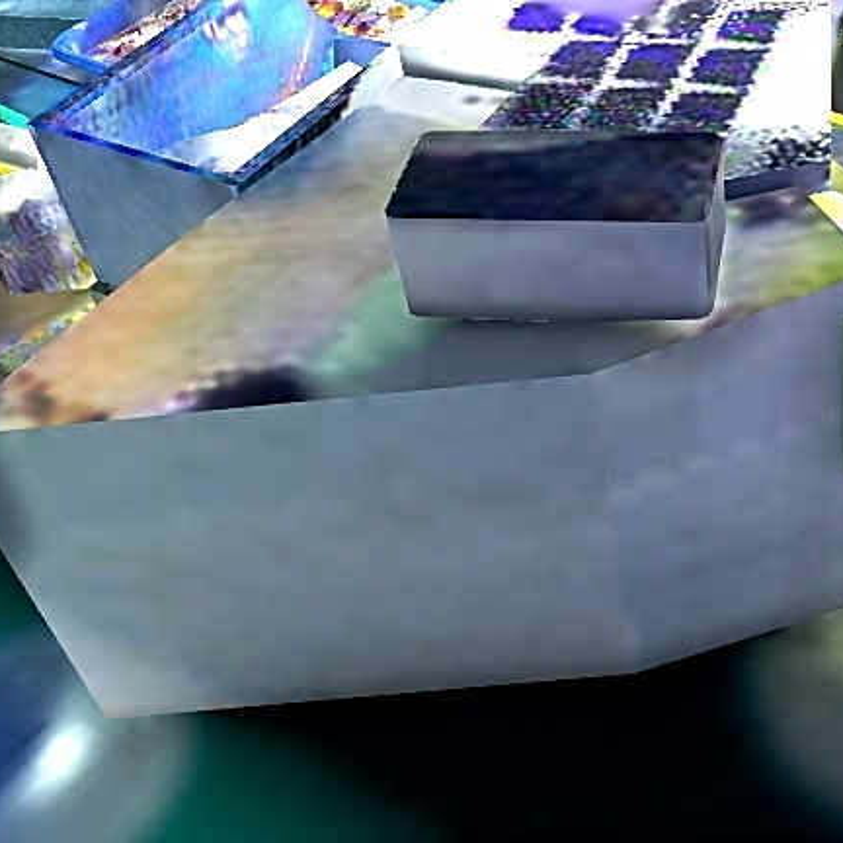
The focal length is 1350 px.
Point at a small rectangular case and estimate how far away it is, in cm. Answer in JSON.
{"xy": [543, 258], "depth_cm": 39.2}
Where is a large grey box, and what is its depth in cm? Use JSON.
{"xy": [211, 500], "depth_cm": 42.7}
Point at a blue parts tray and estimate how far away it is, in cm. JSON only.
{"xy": [90, 34], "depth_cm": 87.2}
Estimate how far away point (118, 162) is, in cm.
52.2
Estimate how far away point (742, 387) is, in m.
0.412
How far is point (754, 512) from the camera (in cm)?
45.2
